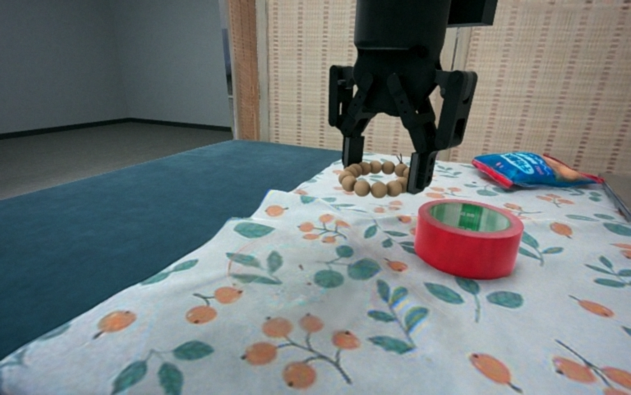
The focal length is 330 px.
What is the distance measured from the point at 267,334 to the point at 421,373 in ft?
0.36

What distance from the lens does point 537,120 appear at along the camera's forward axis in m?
0.77

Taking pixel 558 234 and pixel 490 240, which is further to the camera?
pixel 558 234

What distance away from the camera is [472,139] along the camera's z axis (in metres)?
0.82

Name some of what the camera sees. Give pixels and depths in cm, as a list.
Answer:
- red tape roll (444,228): 31.7 cm
- wooden bead bracelet (394,188): 28.9 cm

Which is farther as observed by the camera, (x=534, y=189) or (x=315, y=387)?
(x=534, y=189)

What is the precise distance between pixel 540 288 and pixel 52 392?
0.38 m

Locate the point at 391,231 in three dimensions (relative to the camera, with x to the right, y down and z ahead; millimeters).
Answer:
(93, 42, 408)

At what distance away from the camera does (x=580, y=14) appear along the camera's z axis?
0.68m

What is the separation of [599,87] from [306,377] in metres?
0.87

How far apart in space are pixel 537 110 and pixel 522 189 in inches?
12.10

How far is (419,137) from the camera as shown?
0.28m

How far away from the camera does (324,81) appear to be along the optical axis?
0.86 metres

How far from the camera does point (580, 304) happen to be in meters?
0.28

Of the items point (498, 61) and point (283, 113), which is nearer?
point (498, 61)

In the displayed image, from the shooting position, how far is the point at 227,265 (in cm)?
33.0

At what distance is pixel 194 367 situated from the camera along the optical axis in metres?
0.22

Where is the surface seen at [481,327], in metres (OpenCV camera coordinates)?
(0.127, 0.099, 0.254)
